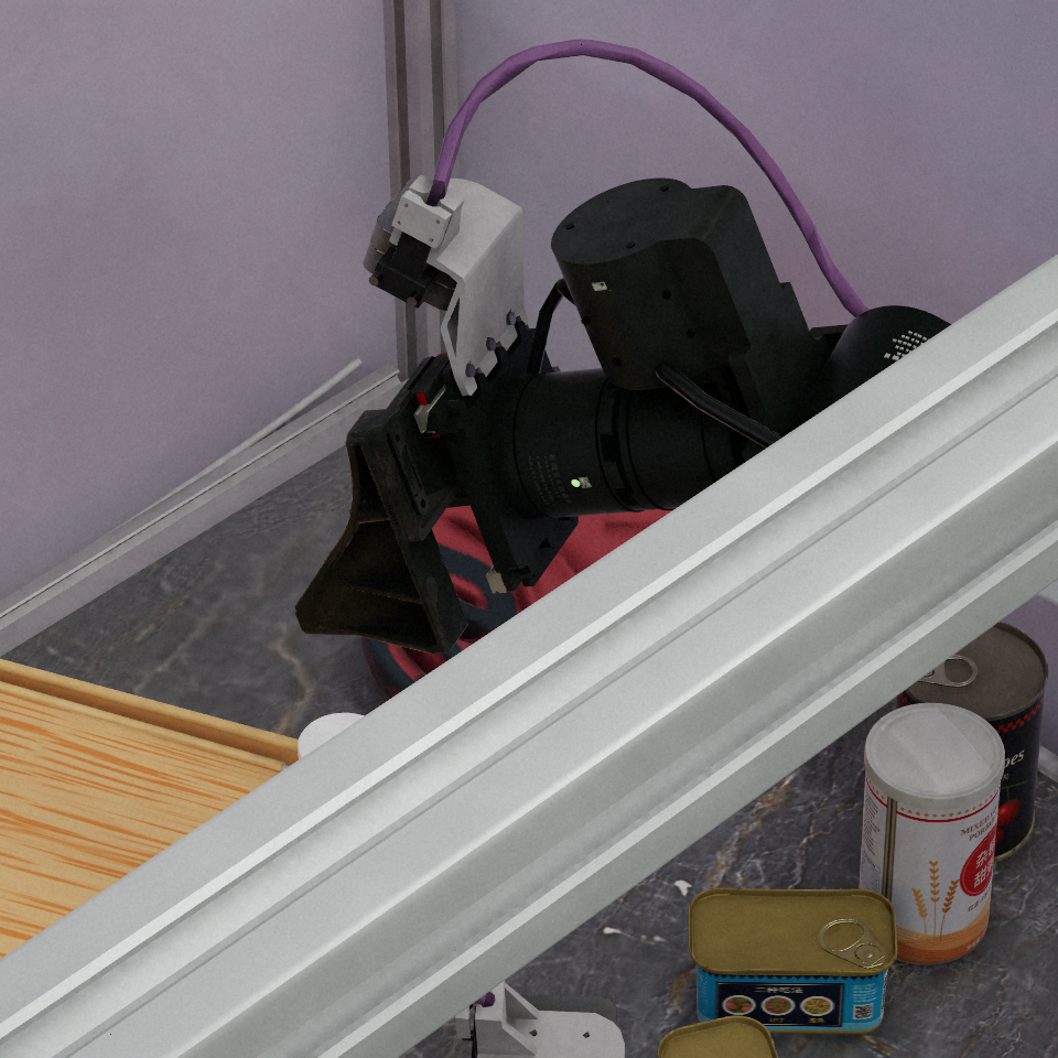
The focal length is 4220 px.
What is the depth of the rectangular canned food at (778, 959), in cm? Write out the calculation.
Actual span ≈ 9.6 cm
Endpoints: (692, 959), (894, 961)
Apparent span = √((894 - 692)² + (961 - 959)²) = 202 px
Depth = focal length · actual span / apparent span = 4220 · 9.6 / 202 = 200.6 cm
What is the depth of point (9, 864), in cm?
171.9
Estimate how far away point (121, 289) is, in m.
2.270
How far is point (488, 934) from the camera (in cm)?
75.8
